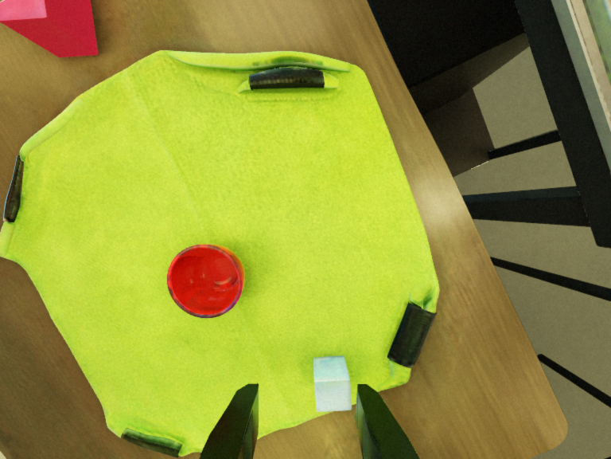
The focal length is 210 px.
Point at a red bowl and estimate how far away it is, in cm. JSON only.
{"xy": [212, 284], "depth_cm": 15.3}
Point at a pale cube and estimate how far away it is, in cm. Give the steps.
Pixel: (331, 385)
Edge pixels: (314, 384), (349, 382)
Span in the image = √((349 − 314)² + (384 − 382)²) = 35 px
Physical span ≈ 2.4 cm
Distance = focal length × physical span / span in the image = 210 × 2.4 / 35 = 14.4 cm
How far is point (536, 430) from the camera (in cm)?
16.9
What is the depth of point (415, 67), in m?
0.364
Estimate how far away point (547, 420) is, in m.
0.168
